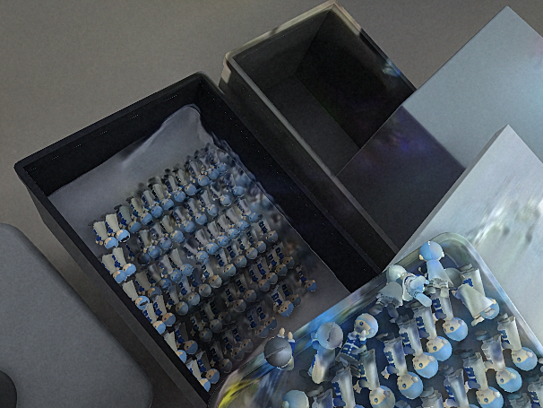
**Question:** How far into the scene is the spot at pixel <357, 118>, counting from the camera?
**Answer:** 107.5 cm.

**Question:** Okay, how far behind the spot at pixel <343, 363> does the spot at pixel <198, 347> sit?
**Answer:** 33.5 cm.

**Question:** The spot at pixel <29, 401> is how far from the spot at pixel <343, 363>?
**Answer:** 65.2 cm.

